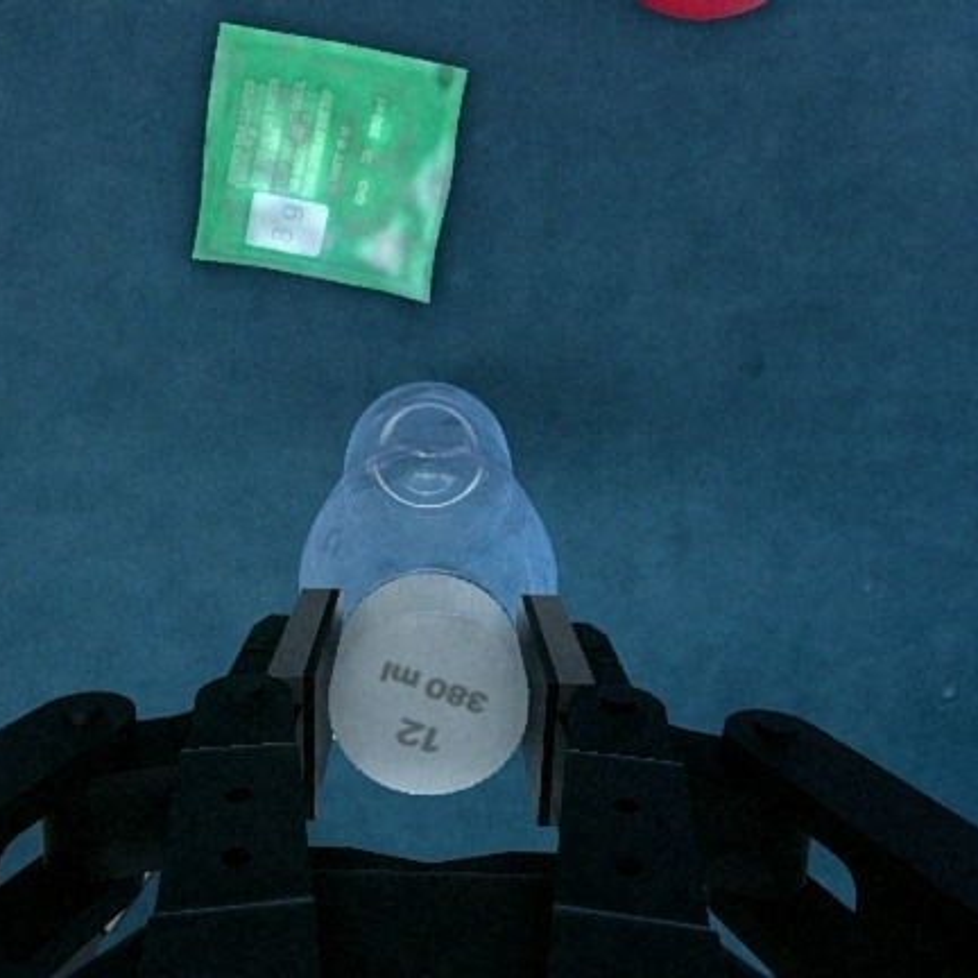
1. How should I move, left or right, to get my gripper in line with the green packet near (379,155)?
left
2. wrist view, how much up or down to line the jaws with the green packet near (379,155)? (Unit: centimeters) Roughly is fine.
10 up
3. my fingertips and the clear bottle near (435,469), less than 2.1 cm apart?
No.
